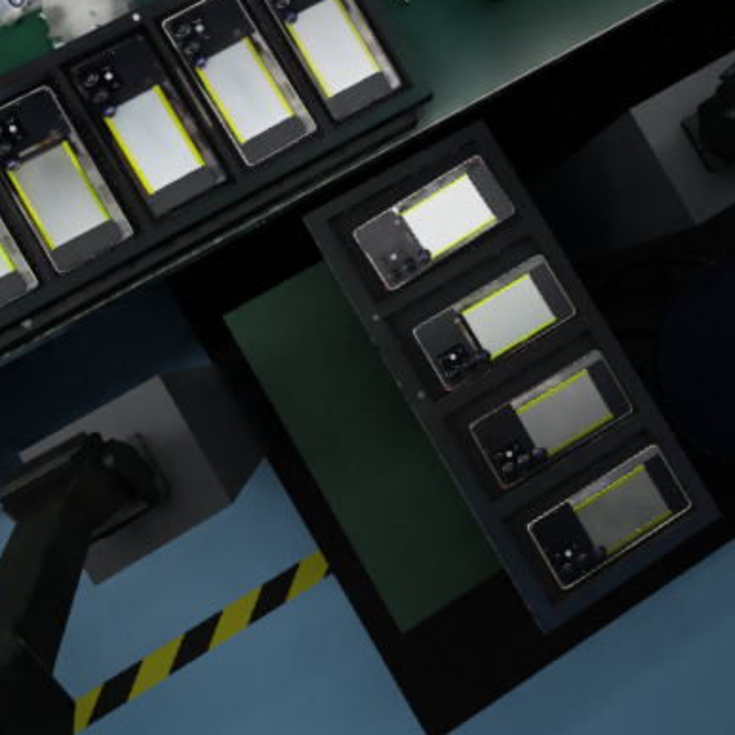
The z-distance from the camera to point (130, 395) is 72cm.
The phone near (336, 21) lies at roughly 71cm from the camera.
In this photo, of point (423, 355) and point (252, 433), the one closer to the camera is point (423, 355).
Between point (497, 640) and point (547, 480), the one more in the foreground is point (547, 480).
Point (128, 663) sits 146cm from the camera.
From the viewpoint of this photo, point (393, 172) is 78cm away.
